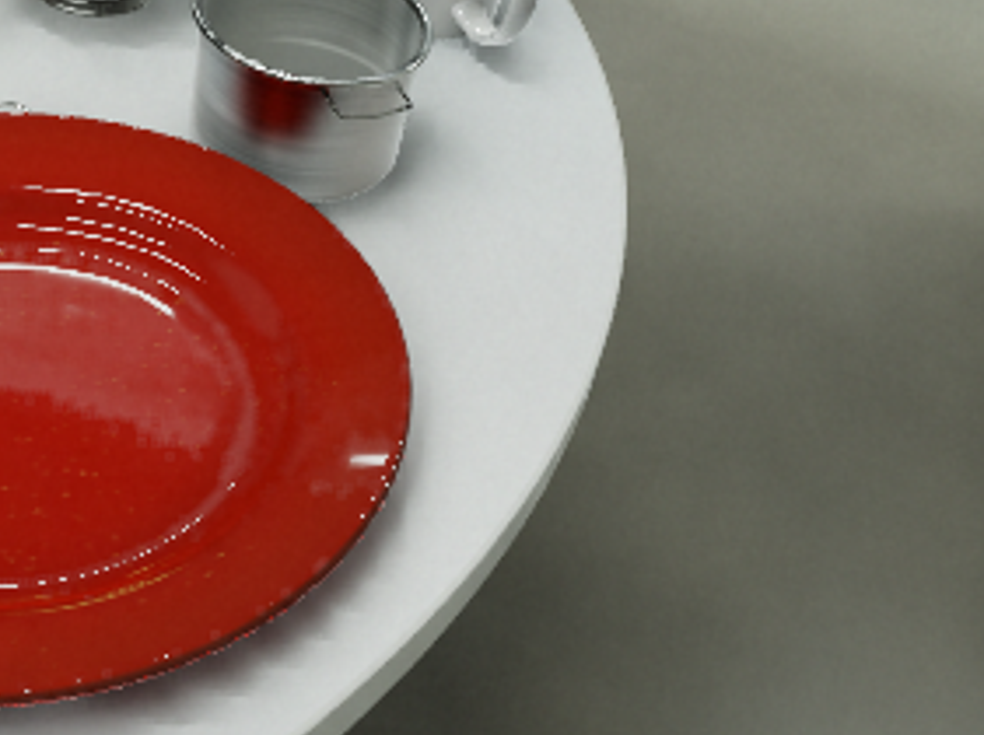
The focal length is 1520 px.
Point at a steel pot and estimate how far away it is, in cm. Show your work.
Pixel: (320, 113)
Edges: (196, 38), (412, 107)
Span in pixels = sqrt((412 - 196)**2 + (107 - 38)**2) = 227 px
Actual span ~ 9.1 cm
Distance = focal length * actual span / span in pixels = 1520 * 9.1 / 227 = 60.9 cm
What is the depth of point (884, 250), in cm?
196.8
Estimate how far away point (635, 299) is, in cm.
176.4
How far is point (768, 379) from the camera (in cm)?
171.4
